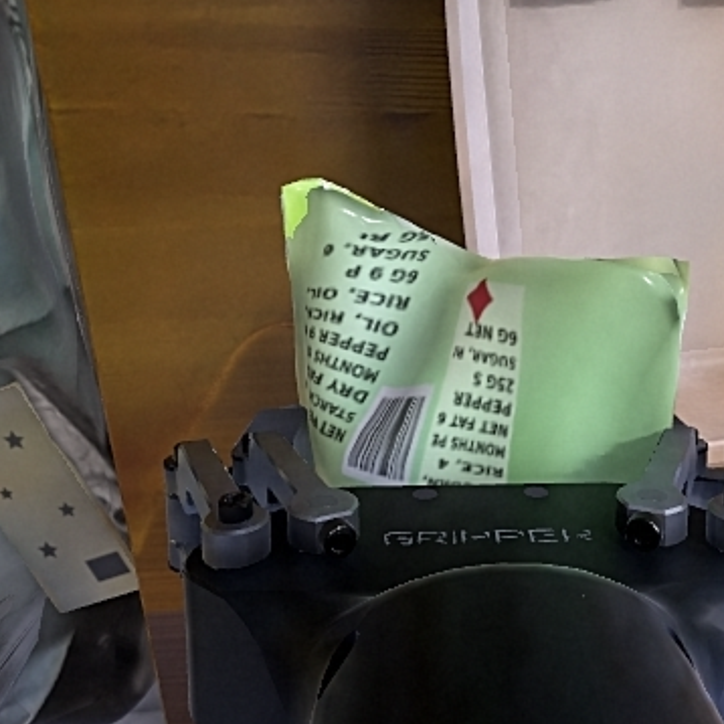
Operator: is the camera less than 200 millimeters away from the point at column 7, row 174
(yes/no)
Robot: no
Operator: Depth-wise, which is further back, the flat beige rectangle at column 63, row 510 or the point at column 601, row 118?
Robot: the flat beige rectangle at column 63, row 510
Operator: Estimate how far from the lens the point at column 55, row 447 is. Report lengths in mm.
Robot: 479 millimeters
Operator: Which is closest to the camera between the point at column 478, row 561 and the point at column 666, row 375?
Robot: the point at column 478, row 561
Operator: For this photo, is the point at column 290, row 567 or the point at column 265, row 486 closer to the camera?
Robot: the point at column 290, row 567
